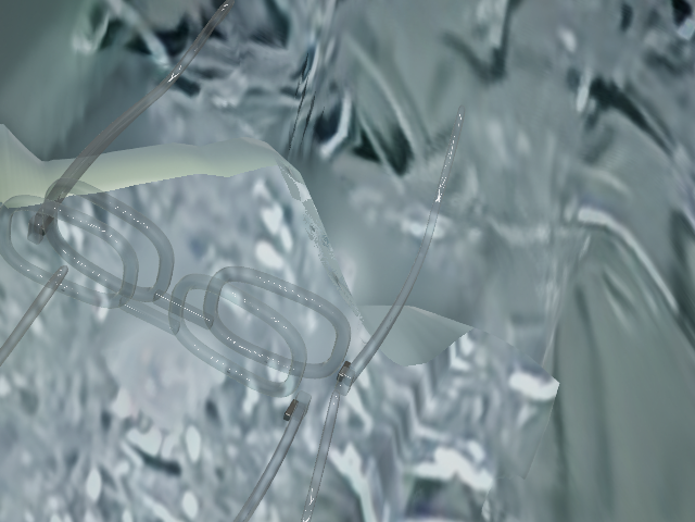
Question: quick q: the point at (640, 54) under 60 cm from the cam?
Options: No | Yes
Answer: No

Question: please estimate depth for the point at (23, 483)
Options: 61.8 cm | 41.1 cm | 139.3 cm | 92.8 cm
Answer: 61.8 cm

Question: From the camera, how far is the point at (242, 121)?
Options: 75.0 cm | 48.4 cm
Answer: 75.0 cm

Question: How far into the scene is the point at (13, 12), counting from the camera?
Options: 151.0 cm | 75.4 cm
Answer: 75.4 cm

